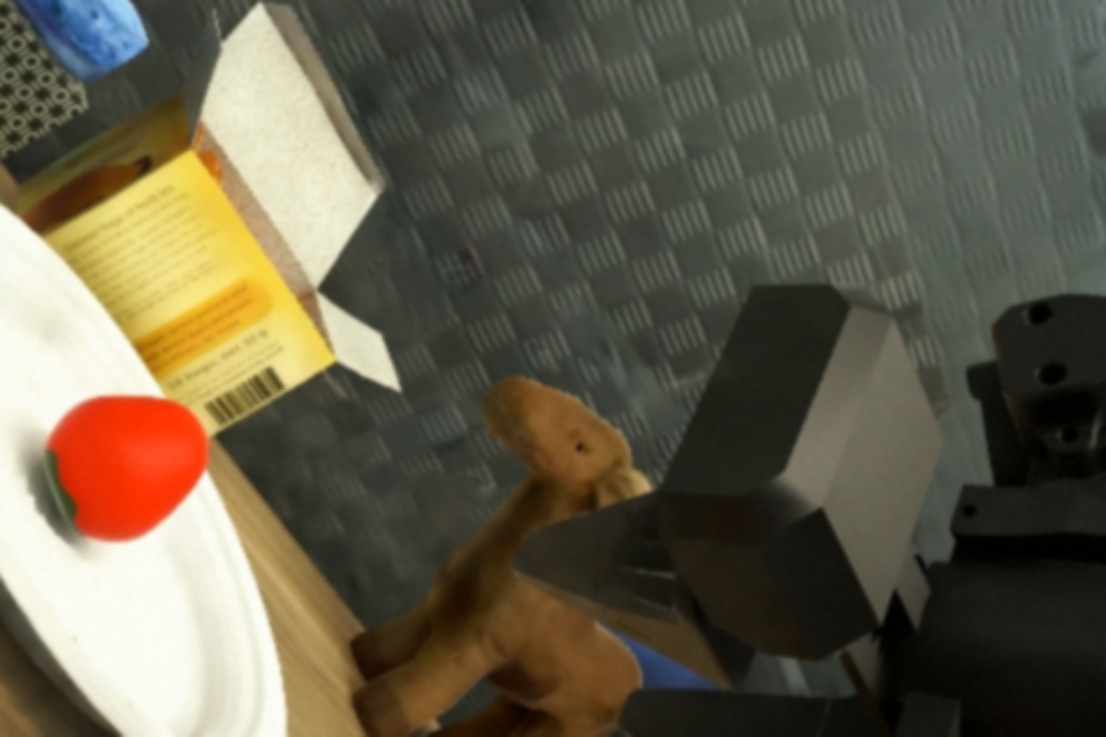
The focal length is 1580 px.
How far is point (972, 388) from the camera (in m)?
0.351
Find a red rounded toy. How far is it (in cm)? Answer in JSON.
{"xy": [121, 457], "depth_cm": 47.9}
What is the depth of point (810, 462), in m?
0.266
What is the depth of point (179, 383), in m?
0.627
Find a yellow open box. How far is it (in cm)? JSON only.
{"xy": [223, 304], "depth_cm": 61.6}
